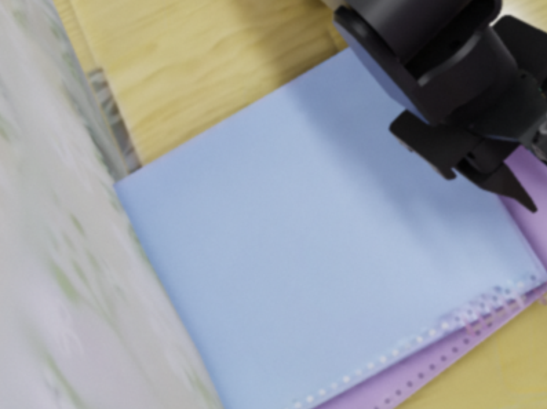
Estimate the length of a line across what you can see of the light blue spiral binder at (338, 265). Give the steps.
Physical span ≈ 21.1 cm
Edge pixels: (246, 107), (395, 363)
Apparent span = sqrt((395 - 246)^2 + (363 - 107)^2) = 296 px
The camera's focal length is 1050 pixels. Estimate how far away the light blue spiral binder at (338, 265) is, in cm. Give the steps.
Distance from the camera = focal length * physical span / apparent span = 1050 * 21.1 / 296 = 74.8 cm
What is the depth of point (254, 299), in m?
0.744
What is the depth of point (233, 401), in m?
0.733
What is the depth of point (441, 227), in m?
0.725
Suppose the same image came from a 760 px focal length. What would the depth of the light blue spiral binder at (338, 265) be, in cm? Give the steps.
Distance from the camera = focal length * physical span / apparent span = 760 * 21.1 / 296 = 54.2 cm
